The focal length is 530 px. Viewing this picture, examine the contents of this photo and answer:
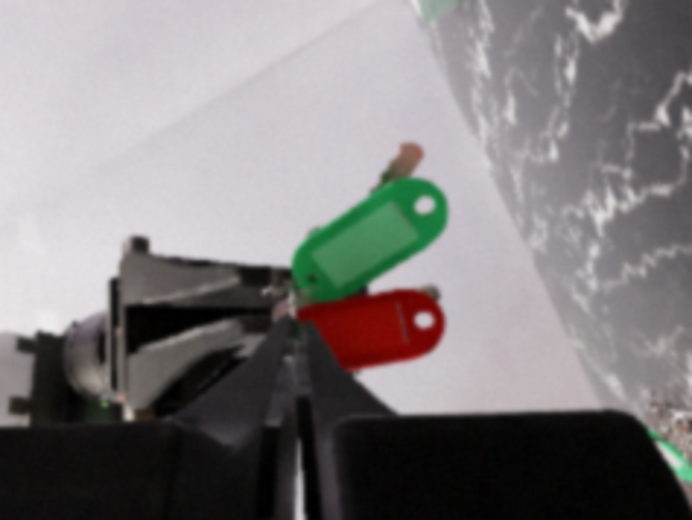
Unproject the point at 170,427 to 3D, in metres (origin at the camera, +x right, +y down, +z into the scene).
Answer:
(-0.011, 0.010, 0.031)

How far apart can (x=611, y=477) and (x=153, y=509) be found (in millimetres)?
27

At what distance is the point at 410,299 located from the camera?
0.155 meters

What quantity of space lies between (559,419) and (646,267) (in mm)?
278

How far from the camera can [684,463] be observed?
1.079 ft

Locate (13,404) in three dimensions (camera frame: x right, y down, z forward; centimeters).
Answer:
(-19.1, 8.3, 29.2)

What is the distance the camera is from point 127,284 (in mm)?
212

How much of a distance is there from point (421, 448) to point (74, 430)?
0.068 feet

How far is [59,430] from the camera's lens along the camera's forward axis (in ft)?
0.101

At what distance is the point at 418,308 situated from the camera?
0.154 metres

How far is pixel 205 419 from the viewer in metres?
0.073

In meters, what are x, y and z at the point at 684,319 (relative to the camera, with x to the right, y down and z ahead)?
(0.159, 0.029, 0.256)

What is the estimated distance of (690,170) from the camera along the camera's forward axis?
0.188 meters

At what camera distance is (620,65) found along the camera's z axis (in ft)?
0.674

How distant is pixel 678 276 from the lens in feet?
0.785
